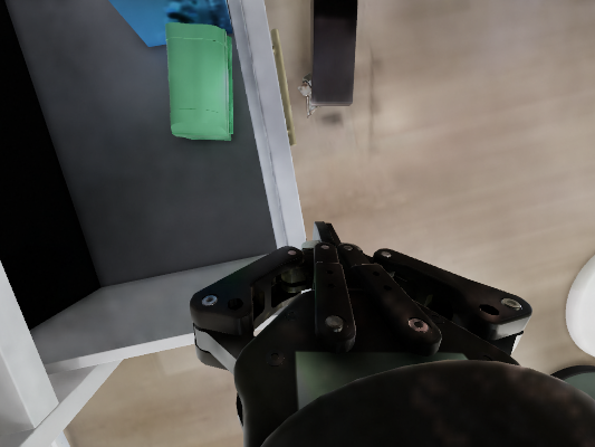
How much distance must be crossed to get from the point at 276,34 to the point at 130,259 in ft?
1.391

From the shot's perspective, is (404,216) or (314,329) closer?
(314,329)

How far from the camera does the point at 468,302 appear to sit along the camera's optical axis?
91mm

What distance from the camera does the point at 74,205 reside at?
1.259 feet

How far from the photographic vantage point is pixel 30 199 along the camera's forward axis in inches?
12.33

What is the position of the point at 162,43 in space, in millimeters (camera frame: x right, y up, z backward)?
(-217, 286, -361)

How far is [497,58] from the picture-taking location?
573mm

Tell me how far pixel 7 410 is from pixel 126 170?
13.06 inches

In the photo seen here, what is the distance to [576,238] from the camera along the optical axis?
677 mm

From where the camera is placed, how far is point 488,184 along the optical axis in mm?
620

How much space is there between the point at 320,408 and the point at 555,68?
912mm

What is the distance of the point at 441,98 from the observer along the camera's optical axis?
0.571 m

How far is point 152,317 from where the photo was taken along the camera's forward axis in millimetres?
262

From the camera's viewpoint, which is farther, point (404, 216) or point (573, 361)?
point (573, 361)

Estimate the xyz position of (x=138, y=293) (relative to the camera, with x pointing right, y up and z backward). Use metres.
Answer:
(-0.247, -0.108, -0.349)

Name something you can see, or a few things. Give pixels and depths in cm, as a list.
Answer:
- green box (197,117): 30.1 cm

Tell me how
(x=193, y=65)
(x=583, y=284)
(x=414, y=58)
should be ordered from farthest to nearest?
(x=583, y=284) > (x=414, y=58) > (x=193, y=65)

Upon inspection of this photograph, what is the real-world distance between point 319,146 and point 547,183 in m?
0.599
